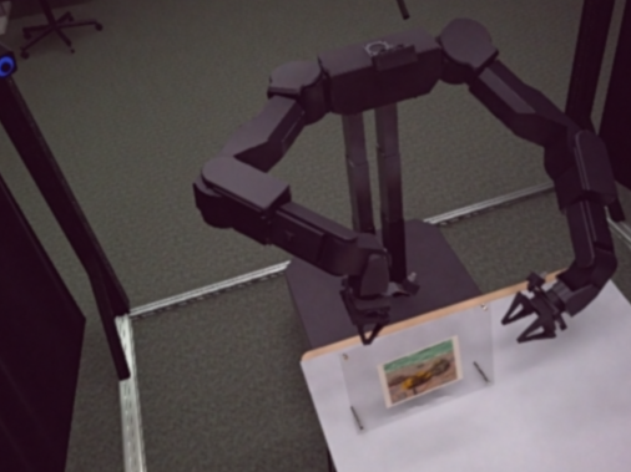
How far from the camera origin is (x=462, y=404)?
52.92 inches

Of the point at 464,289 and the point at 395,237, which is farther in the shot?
the point at 464,289

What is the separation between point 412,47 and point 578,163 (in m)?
0.437

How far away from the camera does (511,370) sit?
54.66 inches

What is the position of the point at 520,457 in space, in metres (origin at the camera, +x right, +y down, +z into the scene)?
(0.418, 0.452, 1.241)

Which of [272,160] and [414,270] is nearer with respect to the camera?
[272,160]

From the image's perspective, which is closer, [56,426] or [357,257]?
[357,257]

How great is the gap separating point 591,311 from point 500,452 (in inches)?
17.64

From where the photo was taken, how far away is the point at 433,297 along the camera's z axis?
2.066 meters

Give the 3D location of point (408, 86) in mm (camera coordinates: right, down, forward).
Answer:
(214, -344, 1399)

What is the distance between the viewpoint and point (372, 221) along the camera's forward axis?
1.824 m

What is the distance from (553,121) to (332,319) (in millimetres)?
993

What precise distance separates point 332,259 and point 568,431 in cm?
65.5

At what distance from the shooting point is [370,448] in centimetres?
129.6

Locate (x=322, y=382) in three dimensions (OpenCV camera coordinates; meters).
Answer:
(0.016, 0.346, 1.430)

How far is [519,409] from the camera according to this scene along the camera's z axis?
1.318 m

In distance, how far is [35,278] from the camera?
6.890 feet

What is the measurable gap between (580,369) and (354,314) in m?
0.608

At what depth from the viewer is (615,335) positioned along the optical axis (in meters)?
1.419

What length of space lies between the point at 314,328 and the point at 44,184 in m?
1.009

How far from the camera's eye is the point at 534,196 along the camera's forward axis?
2.705m

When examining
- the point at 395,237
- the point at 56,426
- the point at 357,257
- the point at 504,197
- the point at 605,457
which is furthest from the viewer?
the point at 504,197

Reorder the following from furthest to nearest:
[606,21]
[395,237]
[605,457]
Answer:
[606,21] → [395,237] → [605,457]
